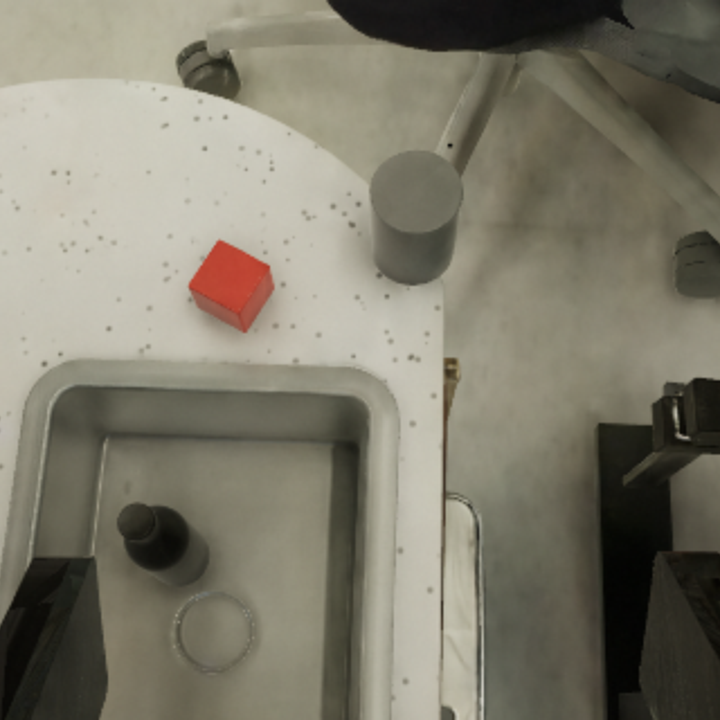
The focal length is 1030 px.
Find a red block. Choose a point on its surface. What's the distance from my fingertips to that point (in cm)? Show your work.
Where the fingertips would meet: pixel (372, 583), depth ≈ 13.8 cm
Red block: pixel (214, 291), depth ≈ 50.1 cm
Forward = object depth − fingertip depth = 50.1 − 13.8 = 36.3 cm
Right of the fingertips ≈ -5.9 cm
Down from the fingertips ≈ -6.3 cm
Total distance = √(forward² + right² + down²) = √(36.3² + (-5.9)² + (-6.3)²) = 37.3 cm
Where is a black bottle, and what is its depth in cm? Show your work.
Position in the image: (174, 563)
Opposite edges: (139, 567), (183, 517)
Size in pixels = √((183 − 139)² + (567 − 517)²) = 67 px
True size ≈ 3.1 cm
Distance from the camera = focal length × true size / size in pixels = 1030 × 3.1 / 67 = 47.7 cm
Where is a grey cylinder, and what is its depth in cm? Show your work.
Position in the image: (428, 199)
Opposite edges: (371, 218), (458, 218)
Size in pixels = 458 − 371 = 87 px
True size ≈ 4.0 cm
Distance from the camera = focal length × true size / size in pixels = 1030 × 4.0 / 87 = 47.4 cm
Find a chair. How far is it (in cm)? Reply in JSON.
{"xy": [570, 77], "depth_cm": 103.1}
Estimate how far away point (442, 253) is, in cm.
50.0
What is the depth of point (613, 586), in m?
0.99
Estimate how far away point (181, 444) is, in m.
0.58
